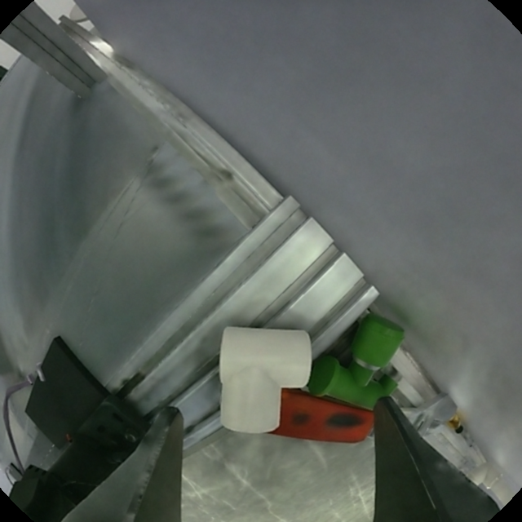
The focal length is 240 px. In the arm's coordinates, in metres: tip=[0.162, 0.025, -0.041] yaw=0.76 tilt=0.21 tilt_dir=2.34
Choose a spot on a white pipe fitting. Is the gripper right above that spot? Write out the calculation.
White pipe fitting: at (269, 354)
Going straight down, the gripper lands at: (278, 395)
Error right in the image ~ -0.004 m
Error up in the image ~ 0.025 m
Image right, in the arm's axes = (cos(yaw), sin(yaw)) = (cos(0.76), sin(0.76)) = (0.725, 0.689)
Image up, in the arm's axes = (-sin(yaw), cos(yaw)) = (-0.689, 0.725)
Move = error right * image right + error up * image up = -0.004 * (0.725, 0.689) + 0.025 * (-0.689, 0.725) = (-0.020, 0.015) m
Target = tip + move = (0.162, 0.025) + (-0.020, 0.015) = (0.142, 0.040) m
Length of the move = sqrt((-0.020)**2 + 0.015**2) = 0.025 m
Lined up (within 0.02 m)? 0.025 >= 0.02, so no
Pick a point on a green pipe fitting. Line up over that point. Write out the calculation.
Green pipe fitting: at (352, 387)
Going straight down, the gripper lands at: (278, 395)
Error right in the image ~ 0.054 m
Error up in the image ~ -0.017 m, after correcting for the viewing angle (in raw pixels, the point is above the landing spot)
Image right, in the arm's axes = (cos(yaw), sin(yaw)) = (cos(0.76), sin(0.76)) = (0.725, 0.689)
Image up, in the arm's axes = (-sin(yaw), cos(yaw)) = (-0.689, 0.725)
Move = error right * image right + error up * image up = 0.054 * (0.725, 0.689) + (-0.017) * (-0.689, 0.725) = (0.051, 0.025) m
Target = tip + move = (0.162, 0.025) + (0.051, 0.025) = (0.213, 0.050) m
Length of the move = sqrt(0.051**2 + 0.025**2) = 0.057 m
Lined up before moving (within 0.02 m)? 0.057 >= 0.02, so no
